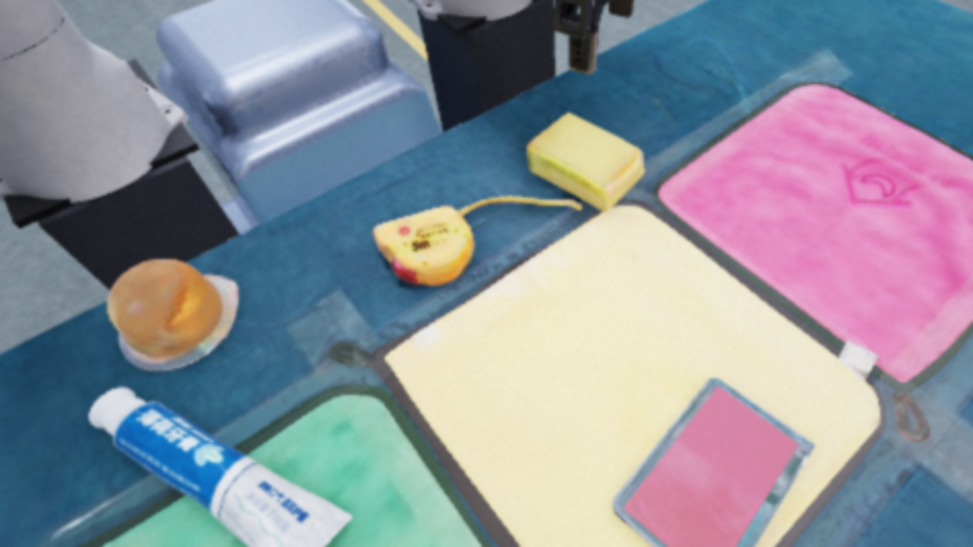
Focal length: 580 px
From the toothpaste tube at (229,494) to the yellow sponge at (574,144) it is 39.6 cm.
The width across the yellow sponge works out to 7.2 cm.
The estimate for the length of the yellow sponge is 10.6 cm.
The toothpaste tube at (229,494) appears at a camera distance of 36.4 cm.
In this photo, of the yellow tape measure and the yellow sponge, the one closer to the camera is the yellow tape measure.
